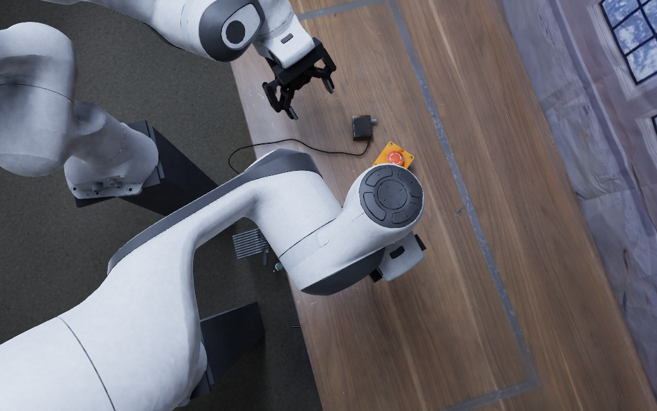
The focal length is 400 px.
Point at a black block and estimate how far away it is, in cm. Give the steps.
Position in the image: (362, 126)
Edges: (364, 115), (364, 140)
Span in the image = 140 - 115 = 25 px
Physical span ≈ 6.2 cm
Distance = focal length · physical span / span in the image = 400 · 6.2 / 25 = 99.2 cm
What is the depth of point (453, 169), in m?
1.012
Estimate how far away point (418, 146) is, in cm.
102.1
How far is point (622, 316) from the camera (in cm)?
95.7
